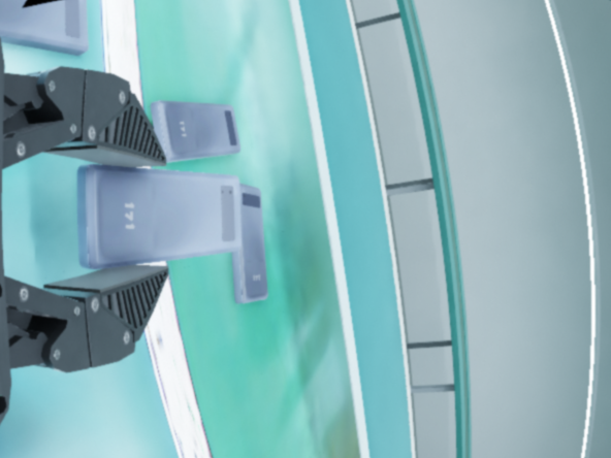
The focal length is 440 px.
1. How far should I advance the hand so its fingertips are level with the speckled edge strip @ (125,63) in millimetres? Reply in plain English.
Moving straight along its axis, the tool tip reaches the level of the speckled edge strip @ (125,63) after 84 millimeters.
2. Sideways, where's the speckled edge strip @ (125,63) compared to the fingertips in millimetres? Reply in plain English.
In the left-right direction, the speckled edge strip @ (125,63) is displaced from the claw by 56 millimeters left.
3. For the gripper to line up with the speckled edge strip @ (125,63), what vertical move in the gripper frame is needed in millimetres? Reply in plain English.
To bring the jaws onto the speckled edge strip @ (125,63) vertically in the wrist view, the gripper should travel 108 millimeters up.
